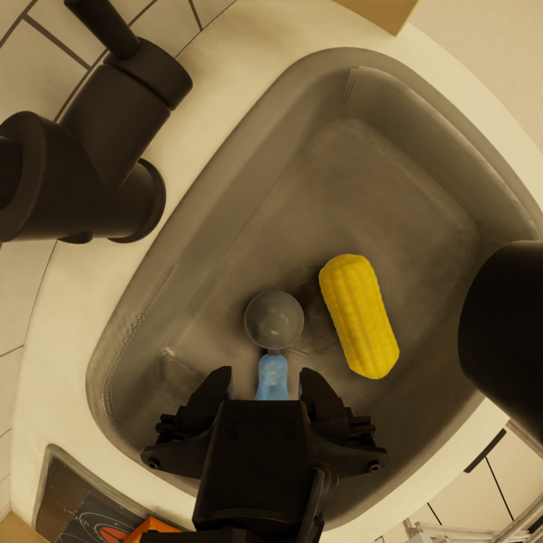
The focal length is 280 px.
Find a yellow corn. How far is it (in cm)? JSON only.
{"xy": [341, 286], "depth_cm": 14.0}
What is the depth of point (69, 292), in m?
0.11
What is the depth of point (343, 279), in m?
0.14
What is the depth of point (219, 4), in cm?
8.7
